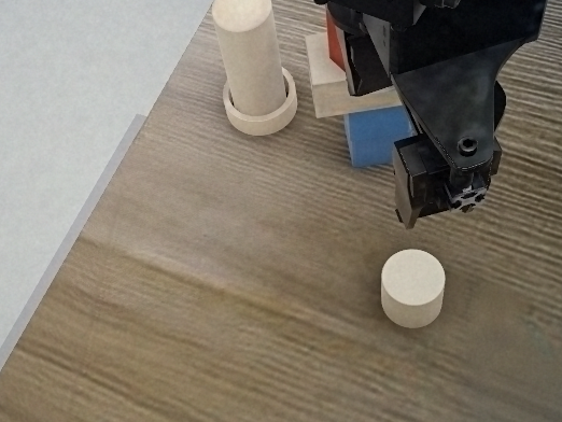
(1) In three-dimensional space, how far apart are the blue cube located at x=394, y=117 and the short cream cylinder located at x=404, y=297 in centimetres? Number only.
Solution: 8.9
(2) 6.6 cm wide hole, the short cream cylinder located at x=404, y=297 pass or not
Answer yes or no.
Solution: Yes.
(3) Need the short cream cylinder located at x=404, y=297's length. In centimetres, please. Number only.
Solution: 4.0
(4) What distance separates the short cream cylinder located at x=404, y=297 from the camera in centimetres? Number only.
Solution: 41.9
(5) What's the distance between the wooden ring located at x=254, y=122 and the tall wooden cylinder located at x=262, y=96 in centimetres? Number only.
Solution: 2.0
